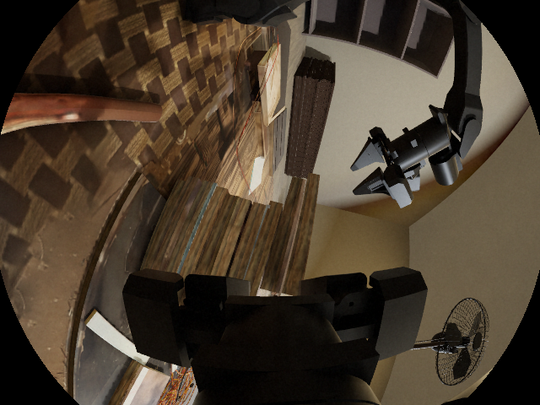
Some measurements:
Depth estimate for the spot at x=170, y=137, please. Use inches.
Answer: 10.8 in.
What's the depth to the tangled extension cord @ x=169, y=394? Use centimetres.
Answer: 28.7 cm.
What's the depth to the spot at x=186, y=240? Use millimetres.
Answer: 262 mm.
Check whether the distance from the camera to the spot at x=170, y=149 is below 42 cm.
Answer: Yes.
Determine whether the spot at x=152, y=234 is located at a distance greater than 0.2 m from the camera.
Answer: Yes.
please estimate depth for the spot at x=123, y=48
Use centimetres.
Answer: 12.2 cm.
